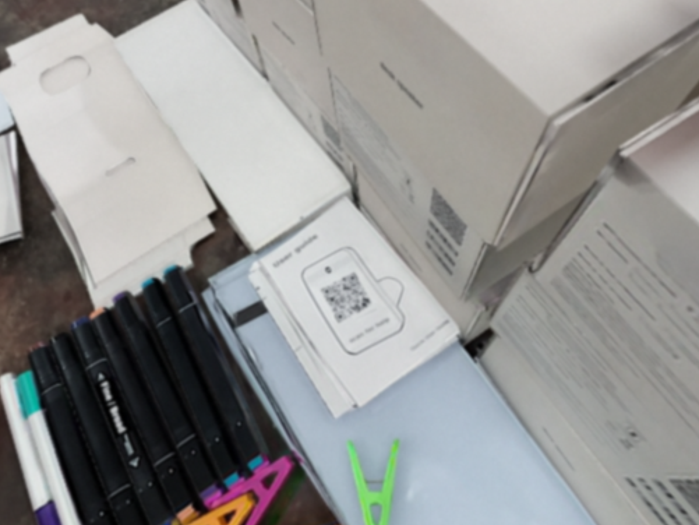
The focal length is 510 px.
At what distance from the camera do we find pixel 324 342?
0.342m

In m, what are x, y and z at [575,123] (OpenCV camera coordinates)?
(0.058, -0.036, 0.130)

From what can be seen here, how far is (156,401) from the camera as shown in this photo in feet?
1.140

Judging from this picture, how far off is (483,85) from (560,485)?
26.4 cm

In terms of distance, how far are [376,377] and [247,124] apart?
0.738 feet

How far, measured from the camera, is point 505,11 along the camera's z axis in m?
0.136

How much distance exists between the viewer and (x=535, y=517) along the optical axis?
0.310 m

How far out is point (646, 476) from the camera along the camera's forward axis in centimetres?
21.2

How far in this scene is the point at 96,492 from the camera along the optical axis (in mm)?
330

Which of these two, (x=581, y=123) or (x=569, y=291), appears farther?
(x=569, y=291)

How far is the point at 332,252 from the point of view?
0.364 meters

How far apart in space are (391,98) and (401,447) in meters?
0.220

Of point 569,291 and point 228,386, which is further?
point 228,386

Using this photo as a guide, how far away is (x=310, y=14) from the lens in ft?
0.846

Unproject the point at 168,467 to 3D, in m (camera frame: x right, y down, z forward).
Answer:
(-0.113, 0.126, 0.332)

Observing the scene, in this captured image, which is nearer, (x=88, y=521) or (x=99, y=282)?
(x=88, y=521)

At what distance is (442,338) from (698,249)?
8.97 inches
